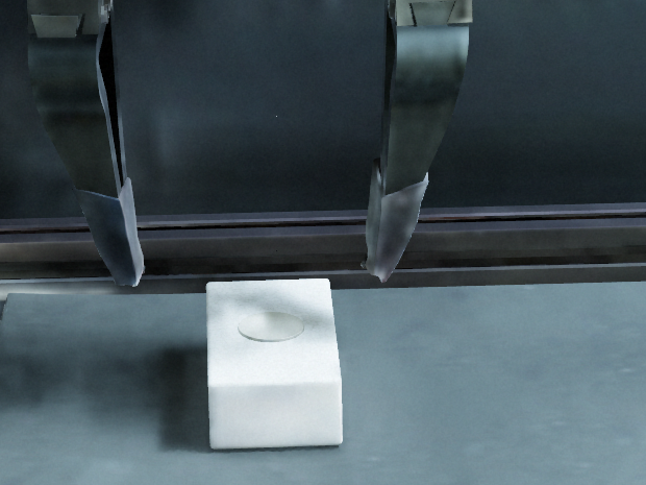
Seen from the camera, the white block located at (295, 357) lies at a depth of 31 in.
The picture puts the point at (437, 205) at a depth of 35 in.
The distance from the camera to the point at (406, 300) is 34 in.
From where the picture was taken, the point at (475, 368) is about 32 in away.
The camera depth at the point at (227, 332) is 32 in.
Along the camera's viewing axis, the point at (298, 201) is 35 in out.
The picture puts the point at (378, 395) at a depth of 32 in.
